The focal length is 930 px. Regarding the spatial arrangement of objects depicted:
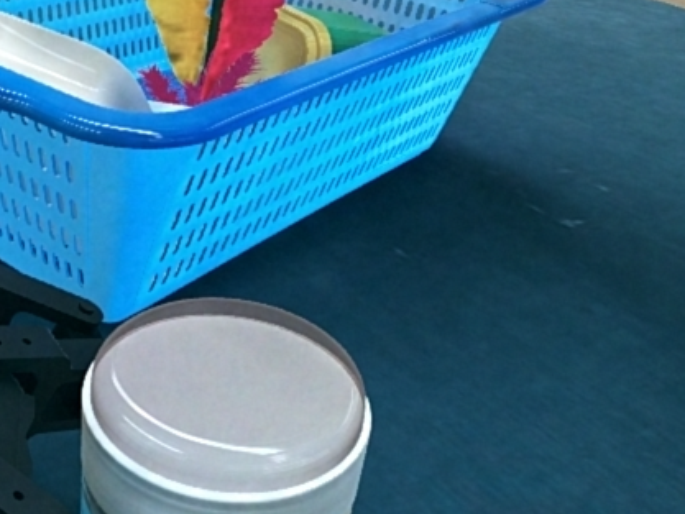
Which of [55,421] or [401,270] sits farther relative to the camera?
[401,270]

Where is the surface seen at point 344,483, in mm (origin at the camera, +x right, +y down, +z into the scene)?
(0, 49, 204)

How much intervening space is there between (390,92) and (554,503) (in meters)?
0.208

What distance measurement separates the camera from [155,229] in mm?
340

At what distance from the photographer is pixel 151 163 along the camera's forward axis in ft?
1.025

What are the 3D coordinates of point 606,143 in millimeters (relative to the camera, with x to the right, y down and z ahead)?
(165, -72, 638)

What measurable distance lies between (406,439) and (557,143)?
33.1 centimetres

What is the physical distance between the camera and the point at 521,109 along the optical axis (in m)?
0.673

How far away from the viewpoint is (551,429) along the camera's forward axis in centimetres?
36.7

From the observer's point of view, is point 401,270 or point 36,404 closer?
point 36,404

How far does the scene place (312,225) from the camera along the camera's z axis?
476 millimetres

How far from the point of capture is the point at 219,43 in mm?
418

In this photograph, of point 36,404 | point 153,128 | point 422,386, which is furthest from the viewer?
point 422,386

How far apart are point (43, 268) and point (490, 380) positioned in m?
0.185

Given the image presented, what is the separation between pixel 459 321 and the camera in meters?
0.422

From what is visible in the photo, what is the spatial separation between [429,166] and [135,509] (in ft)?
1.300

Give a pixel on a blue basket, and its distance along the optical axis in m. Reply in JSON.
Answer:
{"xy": [418, 92], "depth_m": 0.489}

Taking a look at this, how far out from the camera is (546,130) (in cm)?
64.4
